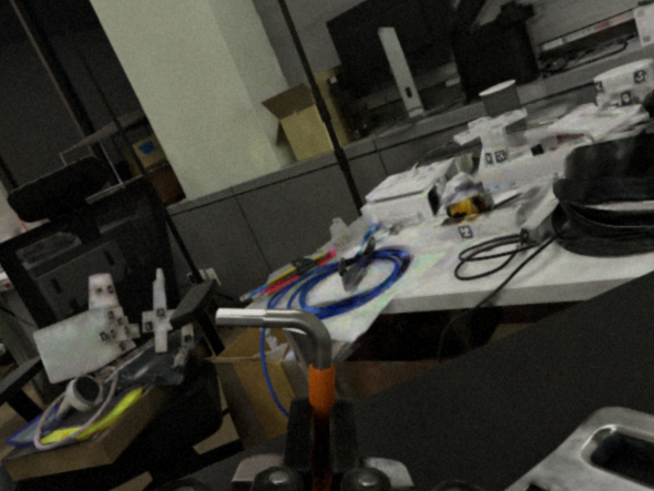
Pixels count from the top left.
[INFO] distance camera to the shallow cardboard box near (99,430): 118 cm.
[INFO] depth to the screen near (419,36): 195 cm.
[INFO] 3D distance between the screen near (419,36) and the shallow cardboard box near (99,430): 165 cm.
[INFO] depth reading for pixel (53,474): 124 cm.
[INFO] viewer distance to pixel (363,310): 72 cm.
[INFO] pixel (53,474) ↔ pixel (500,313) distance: 154 cm.
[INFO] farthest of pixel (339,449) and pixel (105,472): Pixel (105,472).
